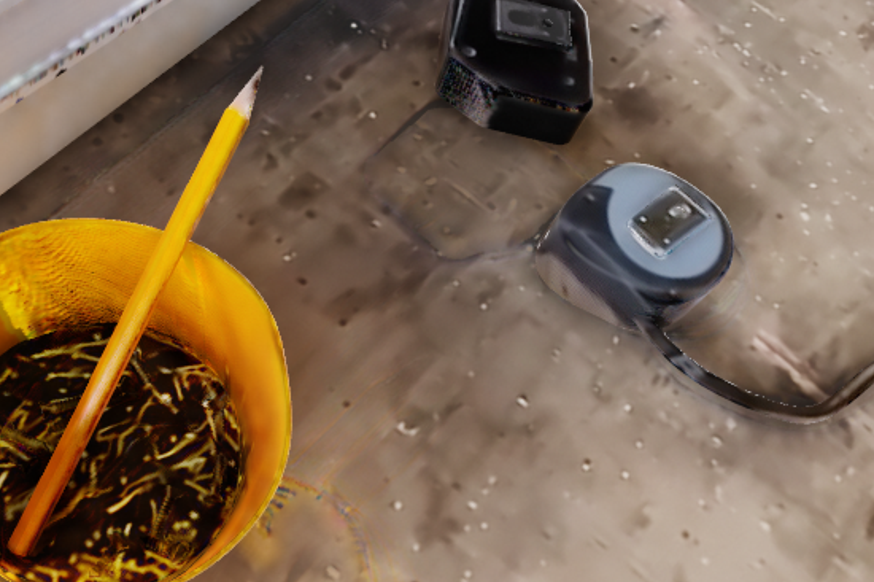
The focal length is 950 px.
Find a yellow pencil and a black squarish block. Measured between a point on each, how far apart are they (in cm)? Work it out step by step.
Yellow pencil: at (181, 231), depth ≈ 28.4 cm
Black squarish block: at (541, 42), depth ≈ 44.0 cm
Offset in the image plane ≈ 17.5 cm
Depth offset = 44.0 − 28.4 = 15.6 cm
Total distance = √(offset in the image plane² + depth offset²) = √(17.5² + 15.6²) = 23.4 cm
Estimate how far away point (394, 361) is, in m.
0.391
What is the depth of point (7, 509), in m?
0.302
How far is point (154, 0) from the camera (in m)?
0.342
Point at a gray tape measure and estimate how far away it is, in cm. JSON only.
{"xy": [645, 226], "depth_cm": 40.0}
